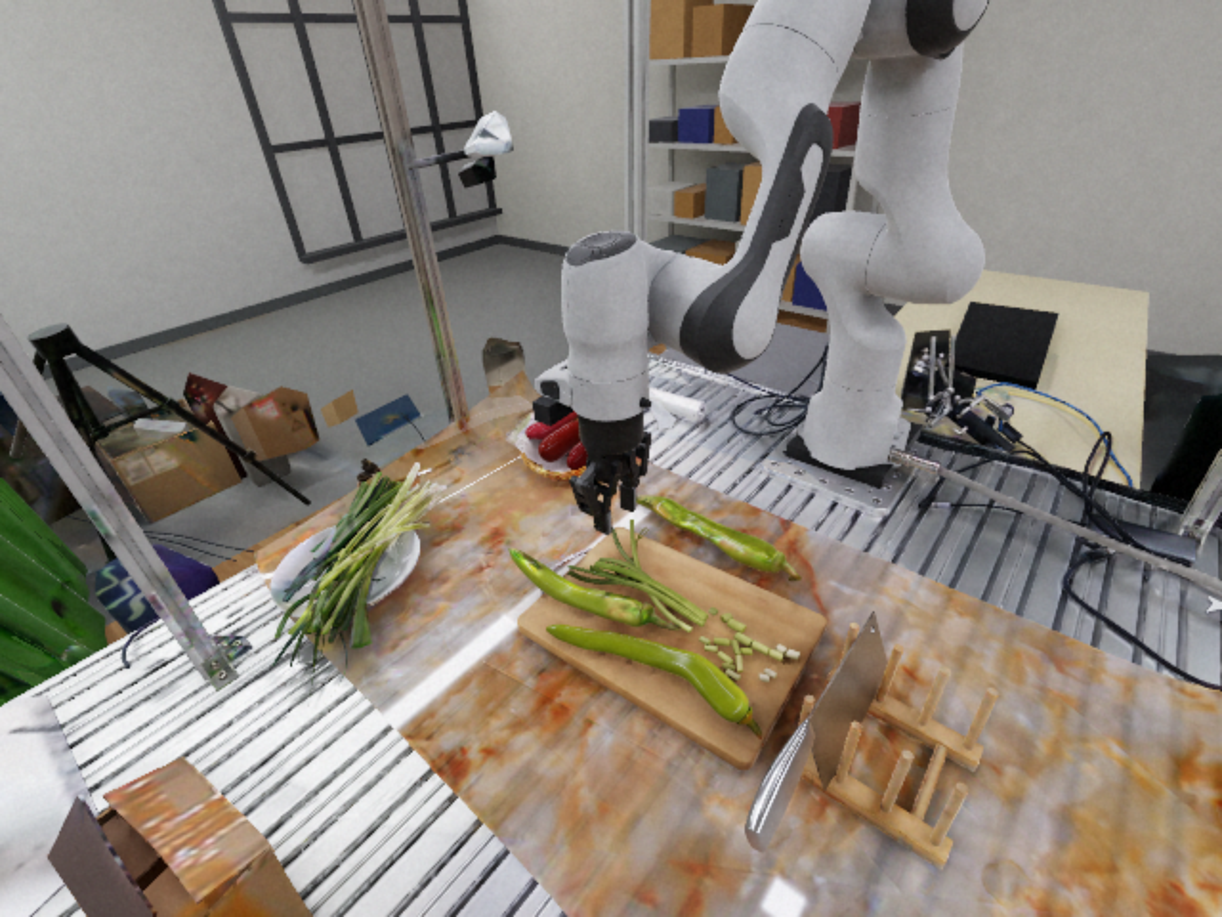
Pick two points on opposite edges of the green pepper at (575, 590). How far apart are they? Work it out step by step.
Real size ≈ 23.1 cm
Edge pixels: (517, 566), (671, 630)
Apparent size = √((671 − 517)² + (630 − 566)²) = 167 px
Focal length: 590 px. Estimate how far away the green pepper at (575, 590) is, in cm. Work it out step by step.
Distance from the camera = focal length × real size / apparent size = 590 × 23.1 / 167 = 81.6 cm
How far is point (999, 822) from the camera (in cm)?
57.0
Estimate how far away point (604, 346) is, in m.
0.584
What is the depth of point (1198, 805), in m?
0.573
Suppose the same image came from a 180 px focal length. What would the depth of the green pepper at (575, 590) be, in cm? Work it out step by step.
Distance from the camera = focal length × real size / apparent size = 180 × 23.1 / 167 = 24.9 cm
